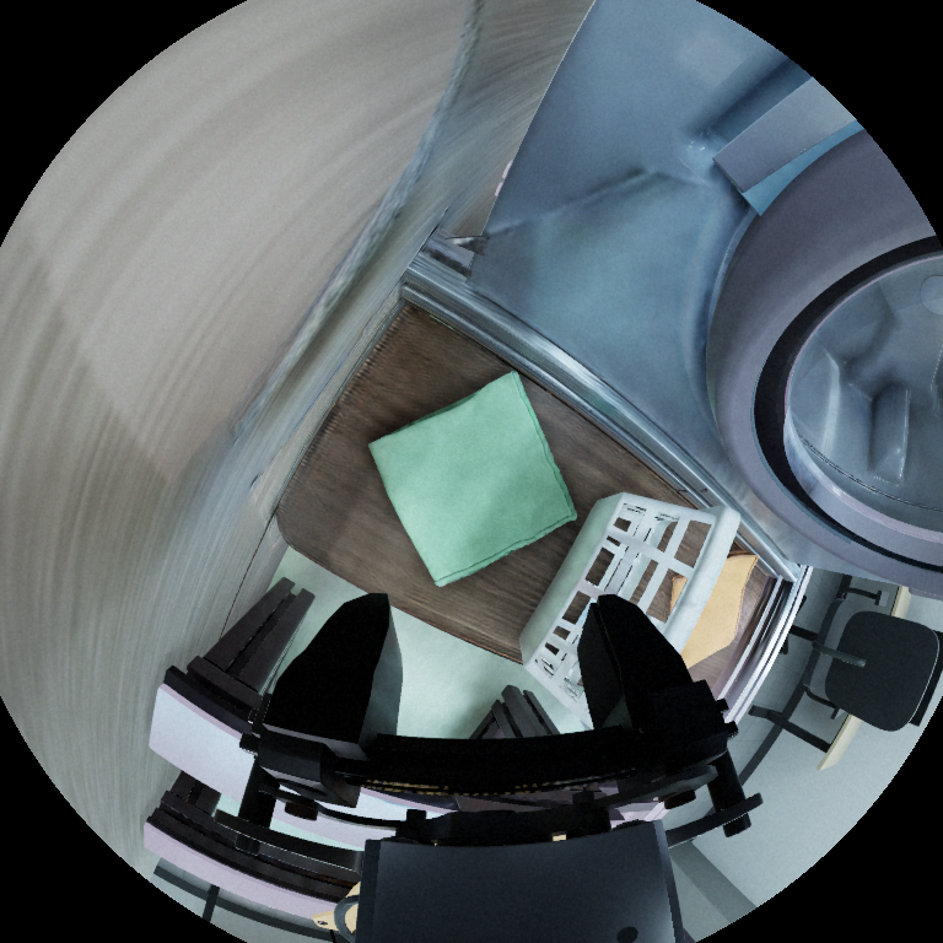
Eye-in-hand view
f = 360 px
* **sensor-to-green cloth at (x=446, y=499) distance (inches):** 8.3
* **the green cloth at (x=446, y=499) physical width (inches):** 4.0
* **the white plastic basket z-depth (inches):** 7.6
